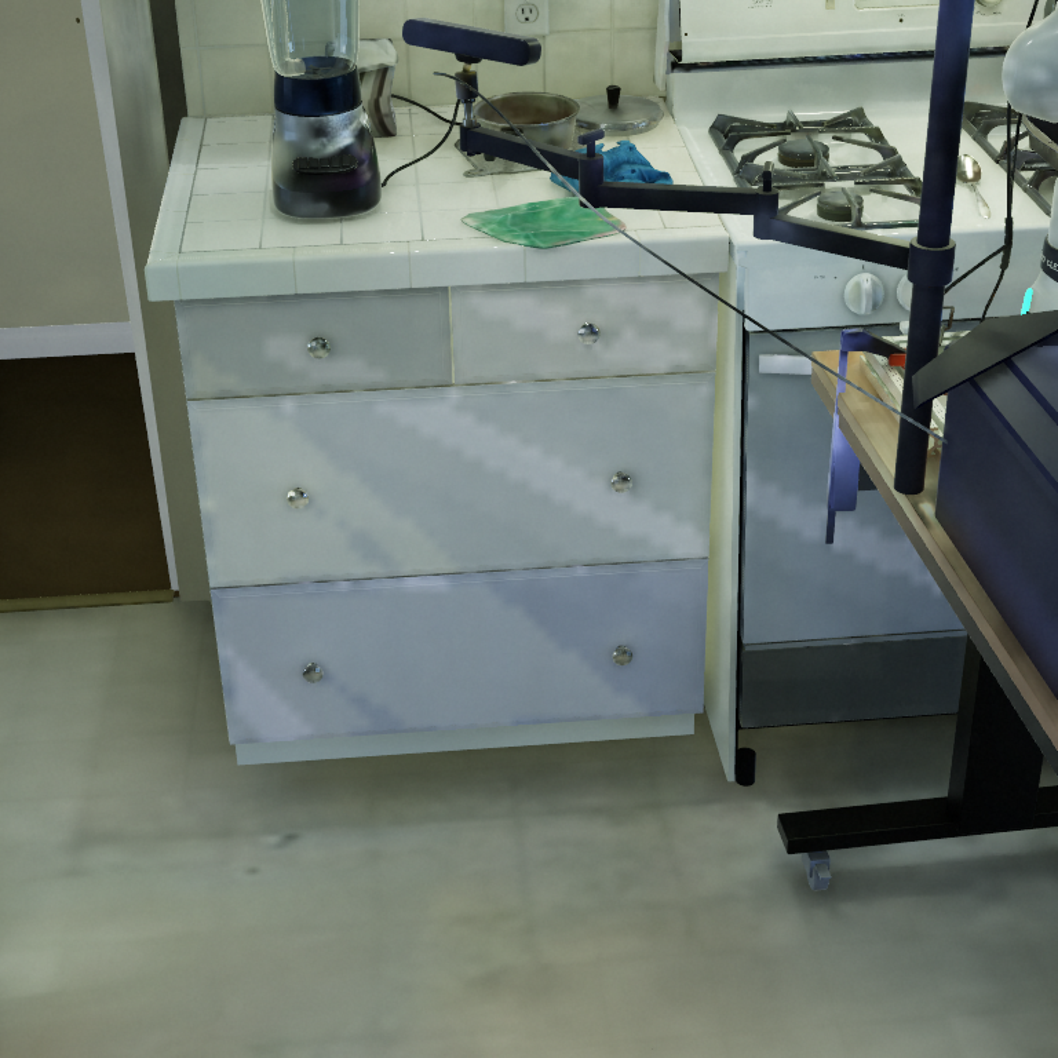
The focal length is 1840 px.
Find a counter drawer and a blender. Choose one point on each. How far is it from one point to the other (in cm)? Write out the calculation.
Counter drawer: pixel (609, 488), depth ≈ 269.6 cm
Blender: pixel (310, 149), depth ≈ 255.8 cm
Gap in the image plane ≈ 62.9 cm
Depth gap = 269.6 − 255.8 = 13.8 cm
Total distance = √(gap in the image plane² + depth gap²) = √(62.9² + 13.8²) = 64.4 cm
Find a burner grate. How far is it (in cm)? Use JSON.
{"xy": [732, 130], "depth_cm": 290.3}
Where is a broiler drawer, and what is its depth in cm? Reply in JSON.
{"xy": [830, 664], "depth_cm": 277.2}
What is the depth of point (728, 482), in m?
2.664
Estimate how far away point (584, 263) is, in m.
2.493
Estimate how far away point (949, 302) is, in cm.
251.2
